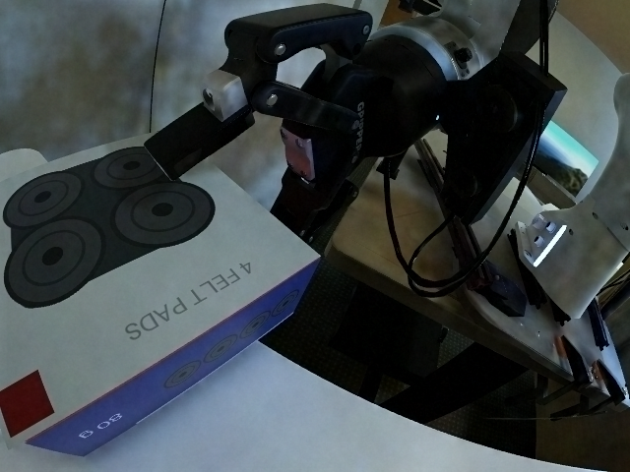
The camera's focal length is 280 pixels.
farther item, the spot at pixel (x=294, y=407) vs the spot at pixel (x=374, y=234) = spot at pixel (x=374, y=234)
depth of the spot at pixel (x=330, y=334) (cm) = 118.1
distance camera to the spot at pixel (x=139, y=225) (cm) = 8.6
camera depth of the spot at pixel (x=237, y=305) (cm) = 7.7
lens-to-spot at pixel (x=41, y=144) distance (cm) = 28.6
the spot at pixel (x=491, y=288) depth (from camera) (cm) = 28.9
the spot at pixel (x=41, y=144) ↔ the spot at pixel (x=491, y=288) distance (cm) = 69.5
